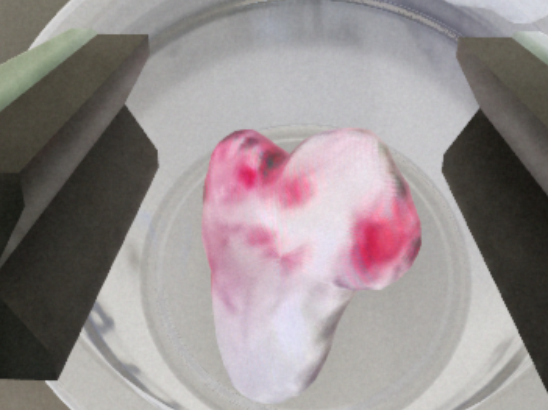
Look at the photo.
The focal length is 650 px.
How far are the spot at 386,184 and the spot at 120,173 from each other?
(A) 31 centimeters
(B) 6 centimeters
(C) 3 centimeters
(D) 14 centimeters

B

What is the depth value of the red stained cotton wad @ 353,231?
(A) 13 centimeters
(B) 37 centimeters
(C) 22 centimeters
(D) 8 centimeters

A

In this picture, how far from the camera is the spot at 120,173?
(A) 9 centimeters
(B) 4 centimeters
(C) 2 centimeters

A

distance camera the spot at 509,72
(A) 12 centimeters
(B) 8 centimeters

B

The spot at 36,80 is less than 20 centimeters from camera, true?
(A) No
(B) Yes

B

